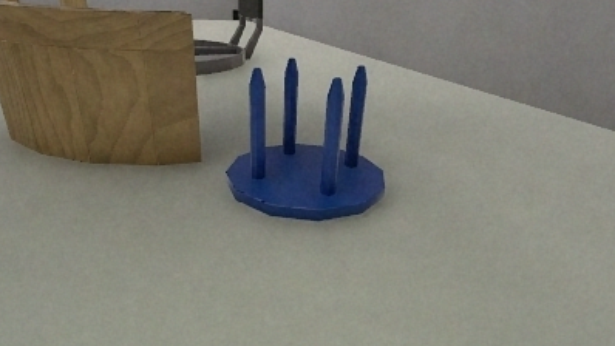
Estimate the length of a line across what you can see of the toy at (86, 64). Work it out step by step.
Real size ≈ 5.2 cm
Endpoints: (81, 162), (89, 7)
Size in the image = √((89 − 81)² + (162 − 7)²) = 155 px
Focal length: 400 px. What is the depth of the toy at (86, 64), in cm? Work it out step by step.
Distance = focal length × real size ÷ size in the image = 400 × 5.2 ÷ 155 = 13.4 cm
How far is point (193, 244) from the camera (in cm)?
10.0
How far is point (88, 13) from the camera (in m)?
0.119
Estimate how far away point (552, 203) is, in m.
0.130
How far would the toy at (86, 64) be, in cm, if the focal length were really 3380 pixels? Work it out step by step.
Distance = focal length × real size ÷ size in the image = 3380 × 5.2 ÷ 155 = 113.4 cm
